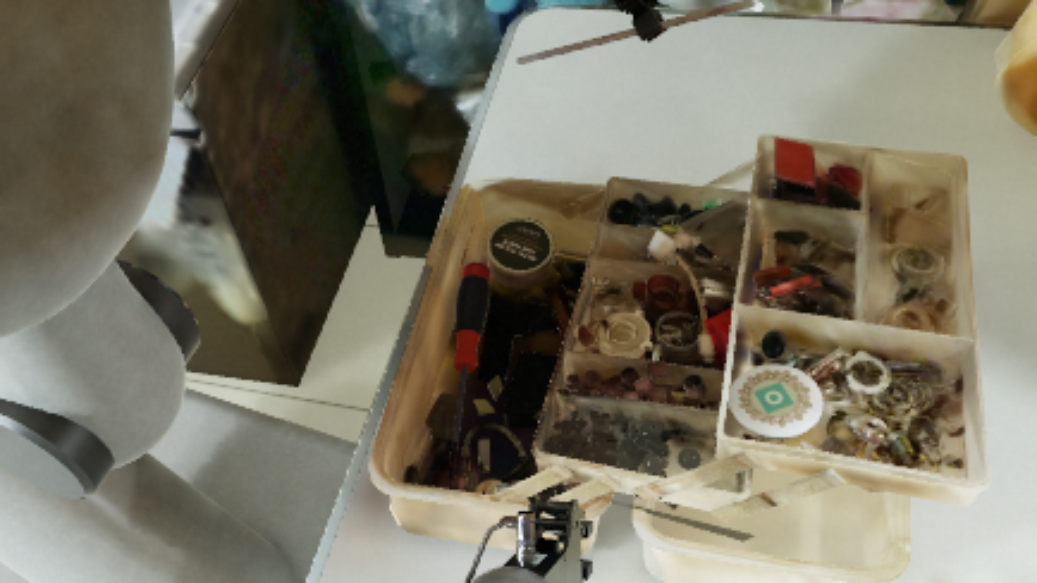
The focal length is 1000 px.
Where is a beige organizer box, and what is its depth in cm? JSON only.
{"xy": [827, 550], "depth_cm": 78.2}
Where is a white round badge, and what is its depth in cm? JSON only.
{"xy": [753, 397], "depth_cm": 66.3}
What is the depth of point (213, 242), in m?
1.347
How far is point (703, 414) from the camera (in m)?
0.716
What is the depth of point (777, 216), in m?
0.756
